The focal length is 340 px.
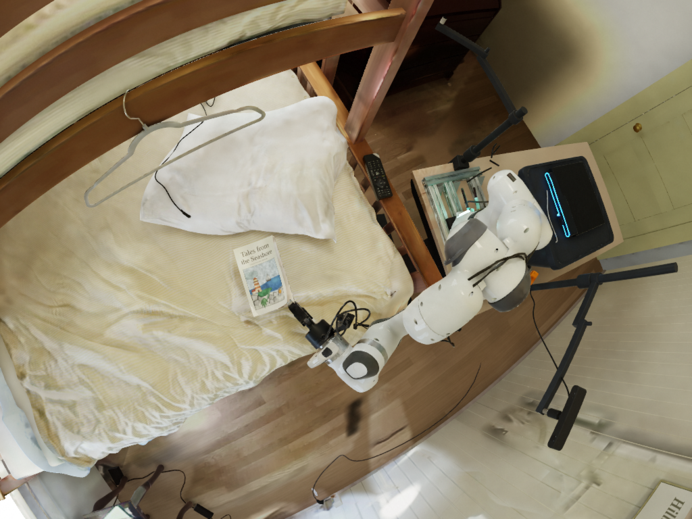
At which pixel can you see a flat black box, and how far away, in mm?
[575, 196], 1072 mm

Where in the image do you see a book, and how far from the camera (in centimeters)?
(265, 284), 90.8 centimeters

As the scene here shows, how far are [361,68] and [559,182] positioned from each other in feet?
4.058

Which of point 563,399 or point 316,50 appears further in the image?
point 563,399

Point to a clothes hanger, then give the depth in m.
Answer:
(130, 149), 0.509 m

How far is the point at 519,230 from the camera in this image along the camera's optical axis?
0.625 metres

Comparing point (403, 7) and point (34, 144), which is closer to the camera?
point (34, 144)

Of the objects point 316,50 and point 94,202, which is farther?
point 94,202

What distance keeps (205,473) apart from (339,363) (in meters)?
1.499

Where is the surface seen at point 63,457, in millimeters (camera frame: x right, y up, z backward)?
(-1113, -780, -817)

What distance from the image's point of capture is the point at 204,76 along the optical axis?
467mm

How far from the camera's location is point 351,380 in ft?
2.874

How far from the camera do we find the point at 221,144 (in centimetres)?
93.5

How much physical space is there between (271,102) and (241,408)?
1.587 meters

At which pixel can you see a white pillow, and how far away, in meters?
(282, 182), 0.967 meters

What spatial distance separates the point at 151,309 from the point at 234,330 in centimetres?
32.3

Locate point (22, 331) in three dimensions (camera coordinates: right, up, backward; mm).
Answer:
(-1250, -278, -845)

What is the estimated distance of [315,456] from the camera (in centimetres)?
175.4

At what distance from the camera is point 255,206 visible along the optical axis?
0.976 m

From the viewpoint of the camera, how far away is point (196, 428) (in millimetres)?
1655

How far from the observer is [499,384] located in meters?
1.966

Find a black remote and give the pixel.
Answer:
[385, 193]
